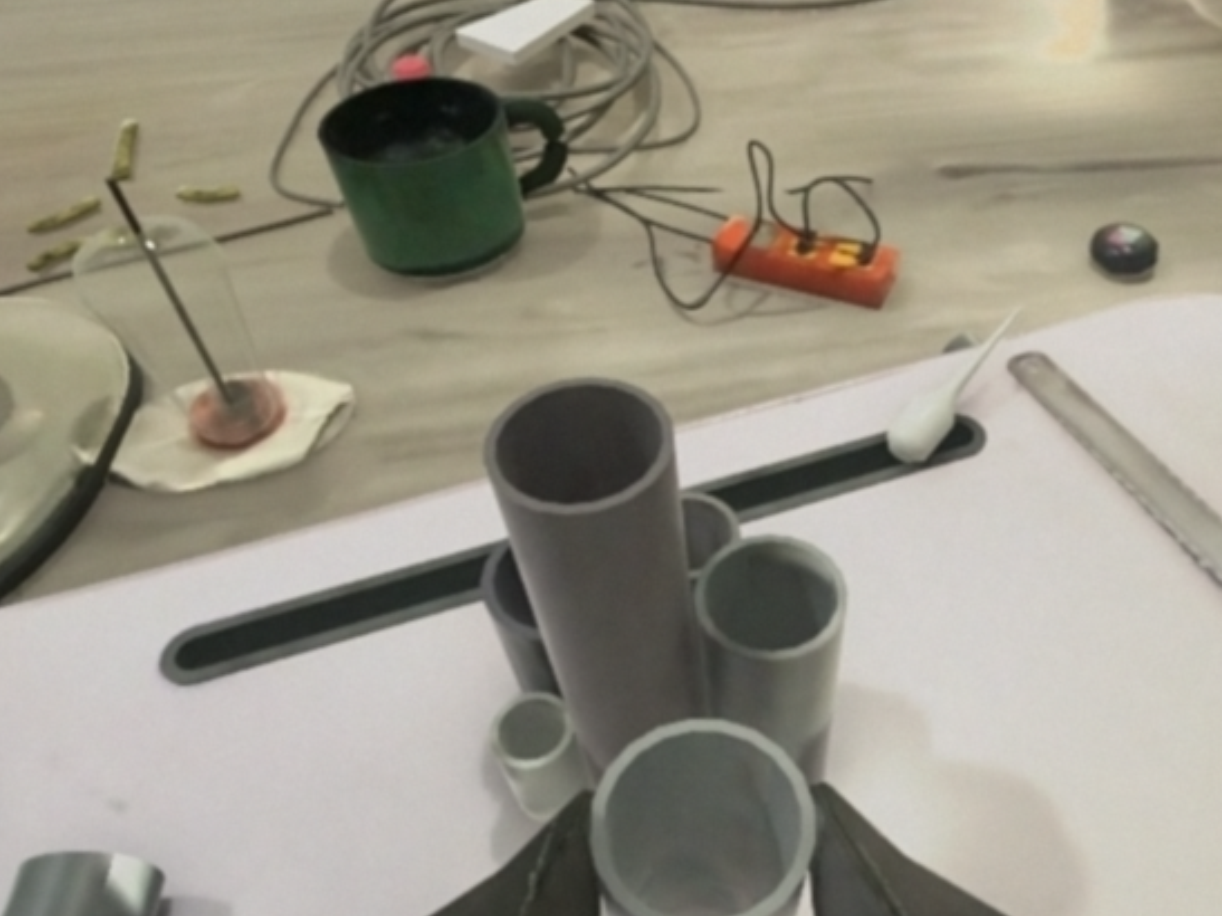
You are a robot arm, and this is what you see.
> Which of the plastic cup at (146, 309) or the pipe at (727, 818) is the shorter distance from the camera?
The pipe.
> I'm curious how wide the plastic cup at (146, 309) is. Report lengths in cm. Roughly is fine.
~9 cm.
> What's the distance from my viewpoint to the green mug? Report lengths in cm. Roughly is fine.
~79 cm.
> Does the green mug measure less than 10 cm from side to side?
No.
